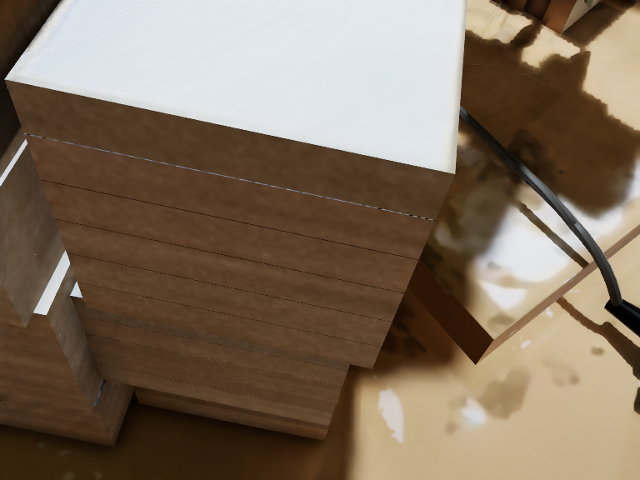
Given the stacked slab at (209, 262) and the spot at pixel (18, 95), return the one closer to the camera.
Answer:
The spot at pixel (18, 95).
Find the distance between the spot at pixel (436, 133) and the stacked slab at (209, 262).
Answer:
About 79 mm.
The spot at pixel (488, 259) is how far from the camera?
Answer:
About 398 mm.
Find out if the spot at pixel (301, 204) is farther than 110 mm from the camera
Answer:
Yes.
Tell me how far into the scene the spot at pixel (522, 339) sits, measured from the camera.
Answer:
About 408 mm.
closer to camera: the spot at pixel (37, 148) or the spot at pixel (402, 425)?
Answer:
The spot at pixel (37, 148).
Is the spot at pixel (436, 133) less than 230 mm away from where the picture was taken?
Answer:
Yes.
